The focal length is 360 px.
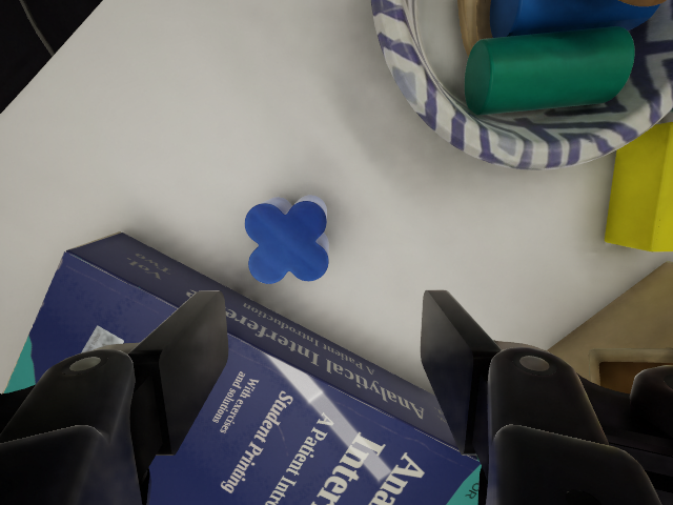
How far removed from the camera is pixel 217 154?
187mm

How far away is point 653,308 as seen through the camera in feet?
0.616

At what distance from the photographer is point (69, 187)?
18.9cm

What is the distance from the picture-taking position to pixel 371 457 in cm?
17.8

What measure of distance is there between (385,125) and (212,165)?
93mm

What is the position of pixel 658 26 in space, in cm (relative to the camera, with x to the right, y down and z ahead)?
(14.4, -10.1, 16.0)

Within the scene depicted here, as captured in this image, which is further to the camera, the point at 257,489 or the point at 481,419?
the point at 257,489

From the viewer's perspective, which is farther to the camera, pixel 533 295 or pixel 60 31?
pixel 60 31

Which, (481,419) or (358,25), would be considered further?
(358,25)

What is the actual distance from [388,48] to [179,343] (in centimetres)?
13.5

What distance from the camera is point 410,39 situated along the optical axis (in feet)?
0.473

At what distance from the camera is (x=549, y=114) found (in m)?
0.178

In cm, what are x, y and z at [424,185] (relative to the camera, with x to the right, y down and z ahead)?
(4.7, -3.6, 19.3)

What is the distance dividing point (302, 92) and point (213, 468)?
194 millimetres

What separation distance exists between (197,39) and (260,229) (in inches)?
4.06

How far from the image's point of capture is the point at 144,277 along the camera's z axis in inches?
6.56

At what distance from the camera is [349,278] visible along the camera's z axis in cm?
20.4
